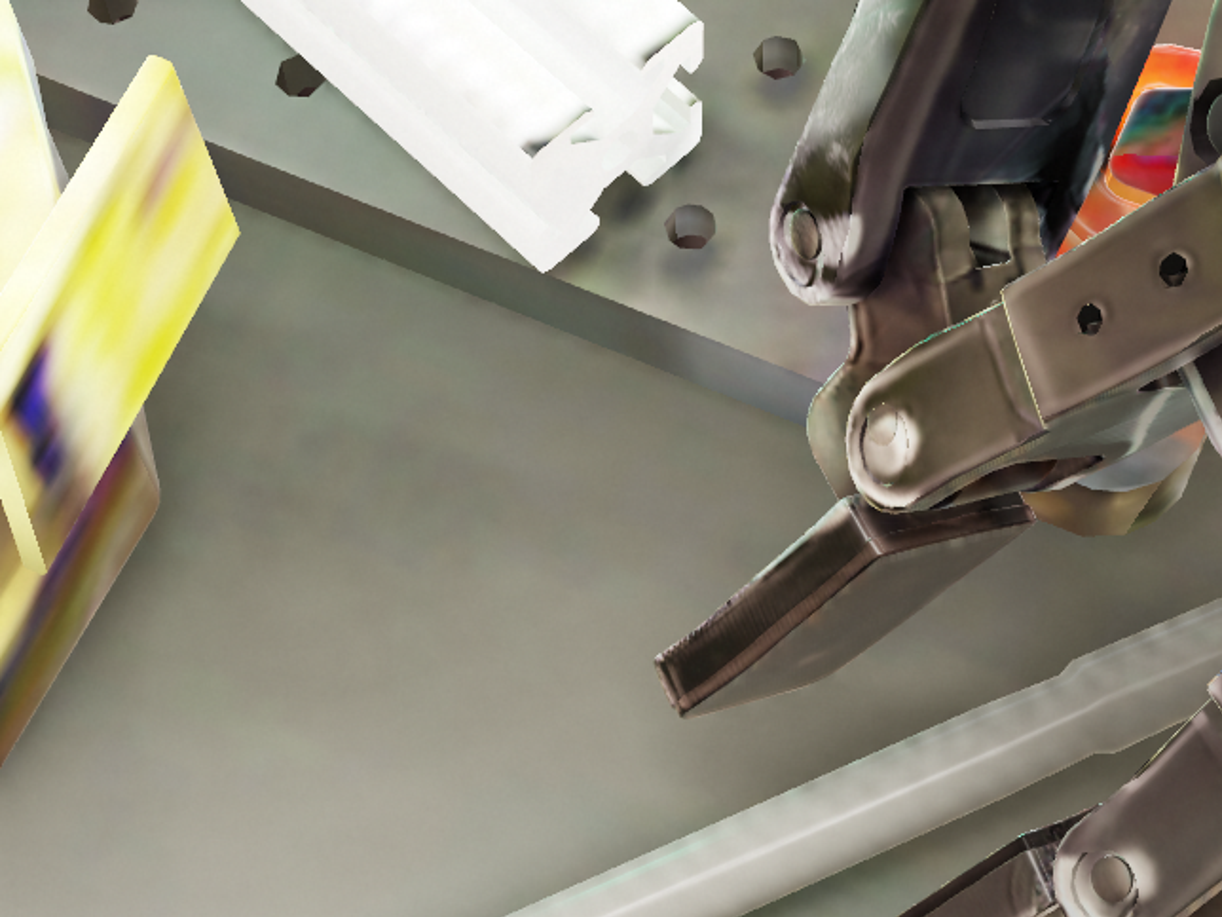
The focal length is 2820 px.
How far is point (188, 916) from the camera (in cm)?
30.5
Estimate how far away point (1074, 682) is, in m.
0.304
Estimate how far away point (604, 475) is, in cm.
32.6
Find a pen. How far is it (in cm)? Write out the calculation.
Location: (640, 916)
Endpoints: (766, 799), (805, 886)
Size in pixels = sqrt((805 - 766)^2 + (886 - 799)^2) = 95 px
True size: about 1.0 cm
Distance = focal length * true size / size in pixels = 2820 * 1.0 / 95 = 29.7 cm
